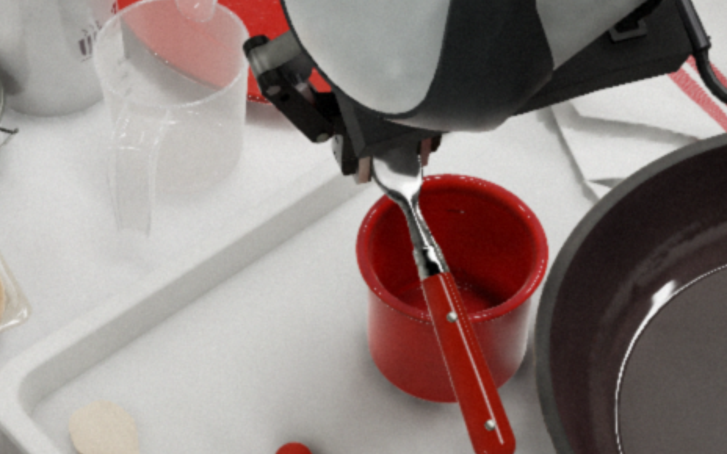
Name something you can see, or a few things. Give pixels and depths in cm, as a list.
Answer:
- fork (403, 179): 90.7 cm
- wooden spoon (101, 434): 99.6 cm
- clear measuring cup (155, 68): 111.3 cm

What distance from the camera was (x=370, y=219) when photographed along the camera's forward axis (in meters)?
0.983

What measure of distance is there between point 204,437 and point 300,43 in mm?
402

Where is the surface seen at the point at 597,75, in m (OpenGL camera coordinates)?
(0.085, 0.055, -0.736)

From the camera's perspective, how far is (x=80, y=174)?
111.5 centimetres

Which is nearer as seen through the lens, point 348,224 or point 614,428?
point 614,428

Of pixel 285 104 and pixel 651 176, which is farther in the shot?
pixel 651 176

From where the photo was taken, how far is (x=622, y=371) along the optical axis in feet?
3.342

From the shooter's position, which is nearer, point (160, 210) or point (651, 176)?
point (651, 176)

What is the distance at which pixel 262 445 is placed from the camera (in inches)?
39.17

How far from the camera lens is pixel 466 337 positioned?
879 millimetres

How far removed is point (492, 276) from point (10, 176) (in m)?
0.275

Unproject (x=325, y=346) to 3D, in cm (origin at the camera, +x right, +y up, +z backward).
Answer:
(-2.0, -6.1, -103.3)

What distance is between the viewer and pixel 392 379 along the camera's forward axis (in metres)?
1.009

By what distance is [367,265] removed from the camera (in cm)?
96.5

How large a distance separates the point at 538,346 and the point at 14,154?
335mm

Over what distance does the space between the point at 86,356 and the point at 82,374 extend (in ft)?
0.036

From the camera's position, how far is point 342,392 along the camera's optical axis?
101.5 cm
